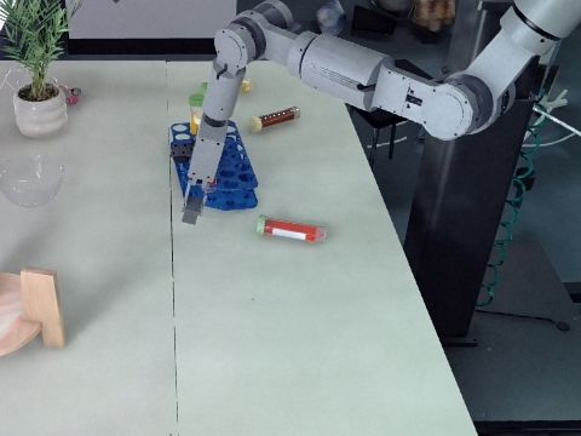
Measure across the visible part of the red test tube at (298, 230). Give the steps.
Physical size ≈ 10.5 cm
Edge pixels: (265, 225), (325, 235)
Size in pixels = sqrt((325 - 265)^2 + (235 - 225)^2) = 61 px
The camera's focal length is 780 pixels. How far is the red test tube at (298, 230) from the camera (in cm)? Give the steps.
Distance from the camera = focal length * physical size / size in pixels = 780 * 10.5 / 61 = 134.3 cm
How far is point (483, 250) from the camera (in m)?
1.520
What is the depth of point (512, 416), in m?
1.510
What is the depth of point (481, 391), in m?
1.557
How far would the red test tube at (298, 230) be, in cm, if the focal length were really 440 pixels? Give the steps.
Distance from the camera = focal length * physical size / size in pixels = 440 * 10.5 / 61 = 75.7 cm
